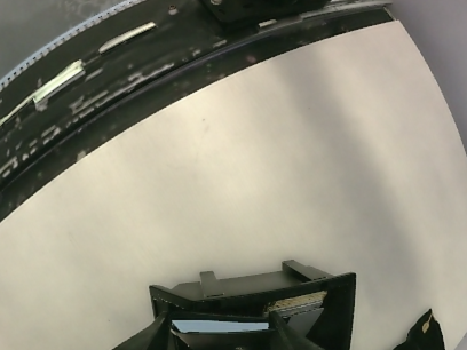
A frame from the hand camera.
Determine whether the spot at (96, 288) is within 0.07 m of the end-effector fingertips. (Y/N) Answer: N
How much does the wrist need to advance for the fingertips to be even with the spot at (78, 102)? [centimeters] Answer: 4.0 cm
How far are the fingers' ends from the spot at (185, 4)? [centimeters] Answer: 36.0 cm
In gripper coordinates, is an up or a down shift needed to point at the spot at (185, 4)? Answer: up
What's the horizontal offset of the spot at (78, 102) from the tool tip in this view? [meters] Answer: left 0.155 m
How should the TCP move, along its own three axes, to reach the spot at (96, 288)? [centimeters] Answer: left 13.2 cm, then up 1.1 cm, then forward 4.6 cm
